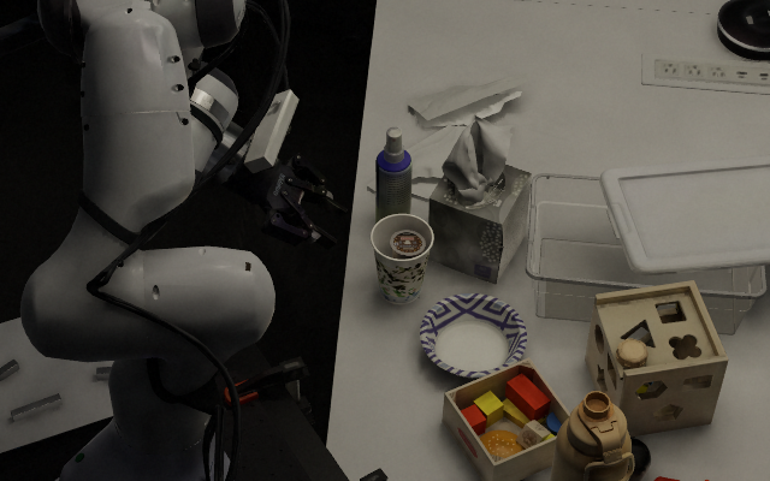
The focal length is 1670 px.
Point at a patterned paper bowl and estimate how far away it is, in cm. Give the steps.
Location: (471, 343)
Opposite edges: (420, 335), (526, 335)
Size in the image = 526 - 420 = 106 px
Physical size ≈ 14.7 cm
Distance = focal length · physical size / size in the image = 1670 · 14.7 / 106 = 231.6 cm
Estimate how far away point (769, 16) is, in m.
2.772
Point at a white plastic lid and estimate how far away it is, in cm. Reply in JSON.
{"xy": [733, 203], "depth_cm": 236.9}
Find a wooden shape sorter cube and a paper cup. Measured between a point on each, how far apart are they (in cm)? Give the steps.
Wooden shape sorter cube: pixel (675, 332), depth ≈ 220.0 cm
Paper cup: pixel (401, 281), depth ≈ 234.5 cm
Difference in the image plane ≈ 36.5 cm
Depth difference = 234.5 - 220.0 = 14.5 cm
Total distance = √(difference in the image plane² + depth difference²) = √(36.5² + 14.5²) = 39.3 cm
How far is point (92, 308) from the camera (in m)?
1.655
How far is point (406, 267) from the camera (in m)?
2.316
